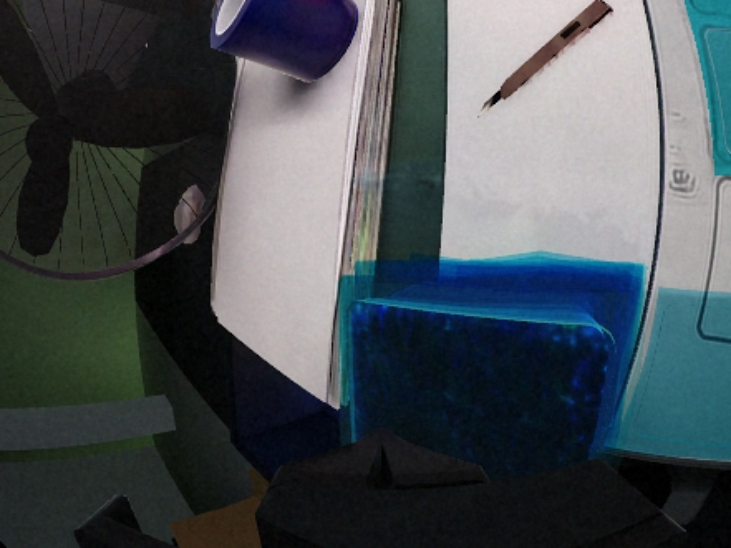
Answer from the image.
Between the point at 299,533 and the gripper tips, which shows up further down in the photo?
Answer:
the point at 299,533
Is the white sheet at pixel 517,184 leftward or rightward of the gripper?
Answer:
right
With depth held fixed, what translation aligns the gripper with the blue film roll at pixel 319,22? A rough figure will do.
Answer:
7 centimeters left; 31 centimeters up
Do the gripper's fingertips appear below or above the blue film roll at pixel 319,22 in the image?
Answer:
below
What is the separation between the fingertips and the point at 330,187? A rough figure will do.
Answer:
27 centimeters
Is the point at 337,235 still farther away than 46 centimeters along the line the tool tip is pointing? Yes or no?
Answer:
no
